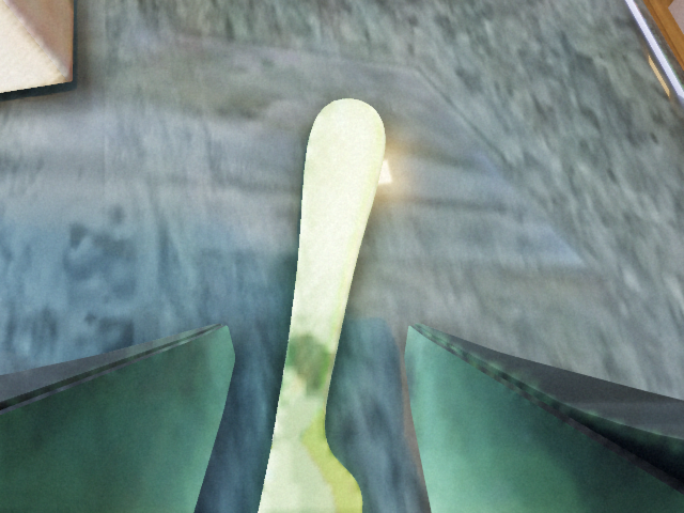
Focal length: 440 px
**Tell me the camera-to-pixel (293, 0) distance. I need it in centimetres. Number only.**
15.4

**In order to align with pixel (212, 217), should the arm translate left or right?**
left

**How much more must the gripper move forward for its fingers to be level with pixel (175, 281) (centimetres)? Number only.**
2.2

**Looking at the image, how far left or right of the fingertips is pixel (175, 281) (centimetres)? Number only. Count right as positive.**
-3.9

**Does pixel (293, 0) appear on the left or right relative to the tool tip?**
left

